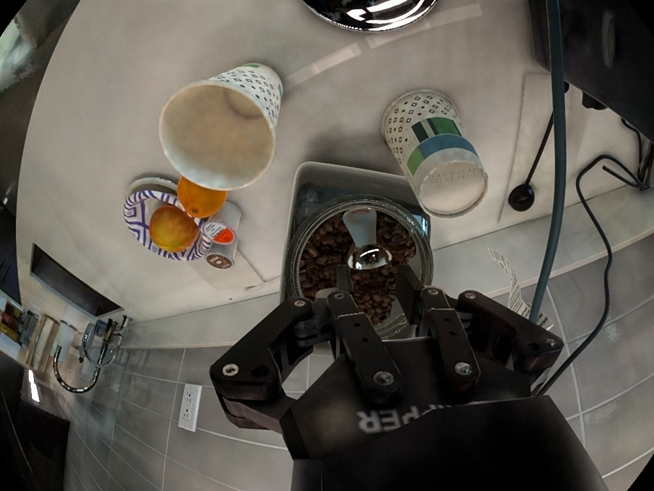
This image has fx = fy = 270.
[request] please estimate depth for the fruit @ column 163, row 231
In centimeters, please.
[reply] 31.9
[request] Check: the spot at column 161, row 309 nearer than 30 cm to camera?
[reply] no
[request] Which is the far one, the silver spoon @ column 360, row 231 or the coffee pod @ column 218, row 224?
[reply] coffee pod
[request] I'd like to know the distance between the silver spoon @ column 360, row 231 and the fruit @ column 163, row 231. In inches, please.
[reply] 10.6
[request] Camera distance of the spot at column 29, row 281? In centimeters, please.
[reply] 72.4
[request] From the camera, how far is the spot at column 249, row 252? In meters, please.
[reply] 0.444
